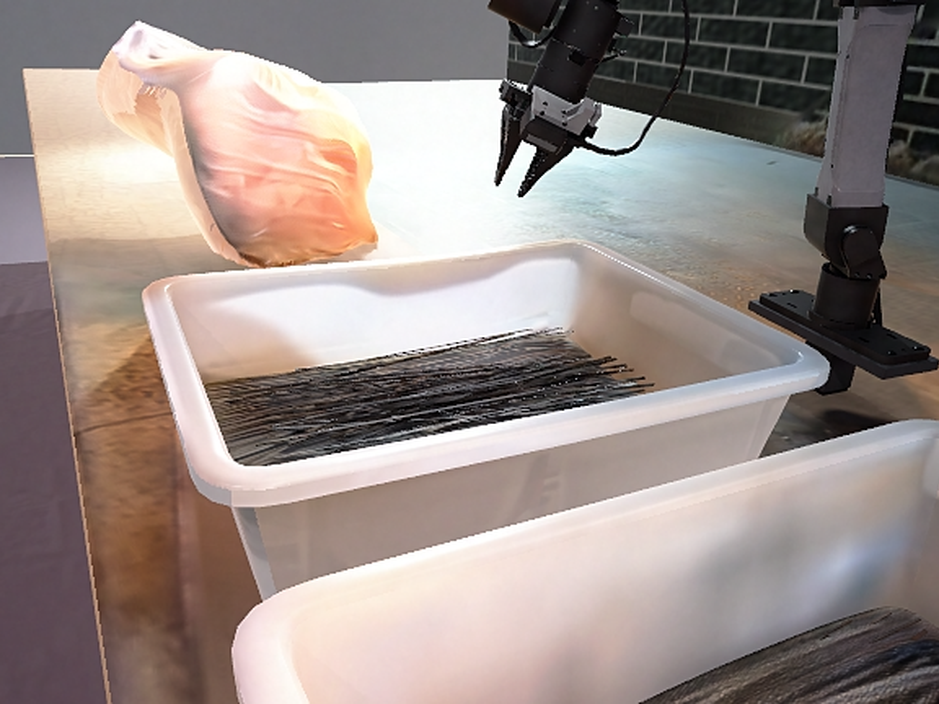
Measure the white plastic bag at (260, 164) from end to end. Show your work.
Real size ≈ 37.7 cm
Endpoints: (104, 113), (366, 200)
Size in pixels = √((366 − 104)² + (200 − 113)²) = 276 px
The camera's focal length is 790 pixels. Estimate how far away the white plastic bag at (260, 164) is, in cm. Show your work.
Distance from the camera = focal length × real size ÷ size in pixels = 790 × 37.7 ÷ 276 = 107.9 cm
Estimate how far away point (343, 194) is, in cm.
109.2
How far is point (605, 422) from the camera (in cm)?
43.6
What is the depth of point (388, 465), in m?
0.382
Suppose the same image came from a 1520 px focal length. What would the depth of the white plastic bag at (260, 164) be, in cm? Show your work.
Distance from the camera = focal length × real size ÷ size in pixels = 1520 × 37.7 ÷ 276 = 207.6 cm
